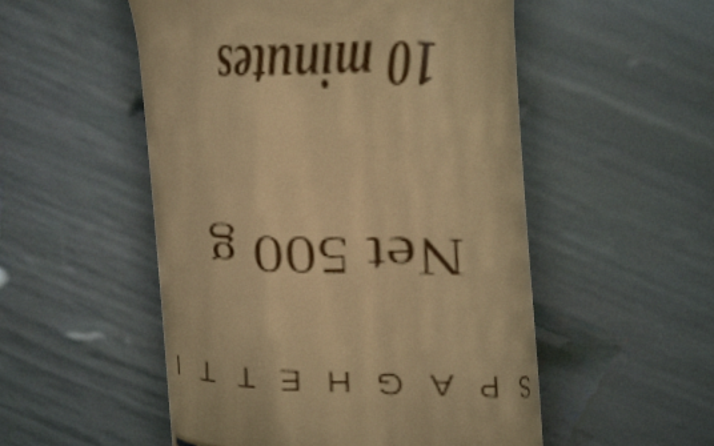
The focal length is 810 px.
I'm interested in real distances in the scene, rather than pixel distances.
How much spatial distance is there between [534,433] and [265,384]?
0.049 metres

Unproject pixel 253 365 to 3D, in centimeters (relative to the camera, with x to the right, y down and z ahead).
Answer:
(-1.8, 2.5, 14.2)

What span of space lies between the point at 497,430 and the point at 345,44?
7.0cm

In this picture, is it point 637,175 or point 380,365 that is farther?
point 637,175

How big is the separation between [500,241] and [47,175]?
9.5cm

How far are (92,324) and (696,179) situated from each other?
0.129 meters

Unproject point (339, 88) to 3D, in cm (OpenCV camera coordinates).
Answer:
(-0.3, -2.2, 13.1)

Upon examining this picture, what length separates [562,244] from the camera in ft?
0.550

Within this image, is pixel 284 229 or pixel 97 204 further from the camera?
pixel 97 204

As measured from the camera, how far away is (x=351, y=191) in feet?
0.437

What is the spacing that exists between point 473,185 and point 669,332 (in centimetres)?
6.4

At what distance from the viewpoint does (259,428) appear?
0.469ft

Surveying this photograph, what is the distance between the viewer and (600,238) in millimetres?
167

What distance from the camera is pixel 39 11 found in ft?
0.538

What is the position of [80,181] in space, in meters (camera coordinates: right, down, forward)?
(-0.058, -0.009, 0.168)

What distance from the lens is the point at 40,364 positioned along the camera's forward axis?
0.172m

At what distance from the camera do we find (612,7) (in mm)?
163

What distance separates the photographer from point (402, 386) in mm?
136

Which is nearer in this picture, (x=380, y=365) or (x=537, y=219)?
(x=380, y=365)

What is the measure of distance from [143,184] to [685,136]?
11.1 centimetres

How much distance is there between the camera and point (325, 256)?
0.446 ft
